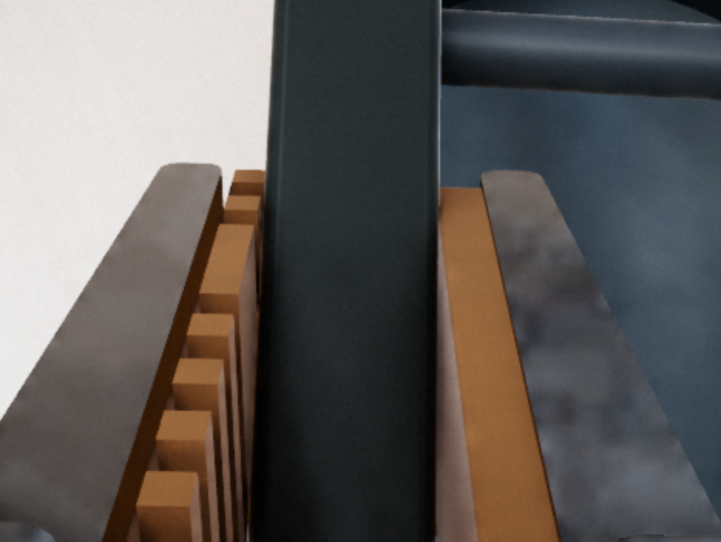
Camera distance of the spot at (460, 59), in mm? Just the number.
70
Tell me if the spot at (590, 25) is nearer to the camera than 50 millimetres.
no
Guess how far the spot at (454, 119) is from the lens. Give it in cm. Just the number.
27.4
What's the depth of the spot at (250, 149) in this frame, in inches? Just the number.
10.9
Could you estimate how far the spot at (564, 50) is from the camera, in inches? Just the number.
2.7
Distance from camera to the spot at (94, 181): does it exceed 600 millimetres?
no
